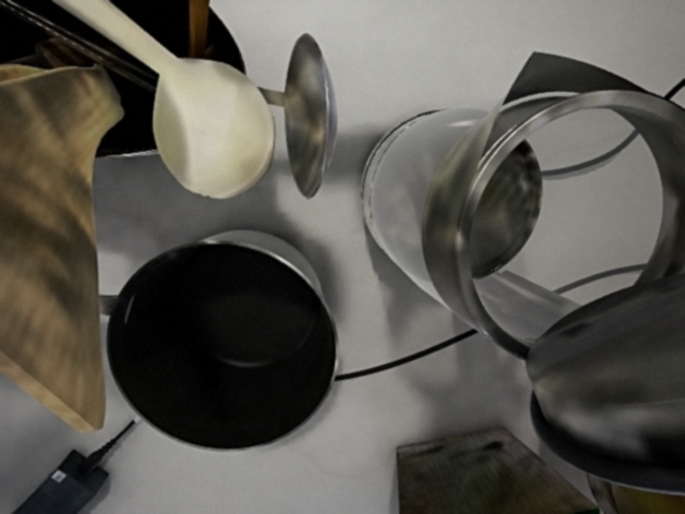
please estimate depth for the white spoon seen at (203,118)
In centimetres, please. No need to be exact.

22 cm.

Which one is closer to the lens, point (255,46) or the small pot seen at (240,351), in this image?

Point (255,46).

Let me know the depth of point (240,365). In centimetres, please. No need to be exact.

42 cm.

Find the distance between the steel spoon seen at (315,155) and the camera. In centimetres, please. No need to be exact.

18 cm.

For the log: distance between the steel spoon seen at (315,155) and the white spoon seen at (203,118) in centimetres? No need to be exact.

8 cm.

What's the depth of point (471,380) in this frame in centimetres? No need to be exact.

44 cm.

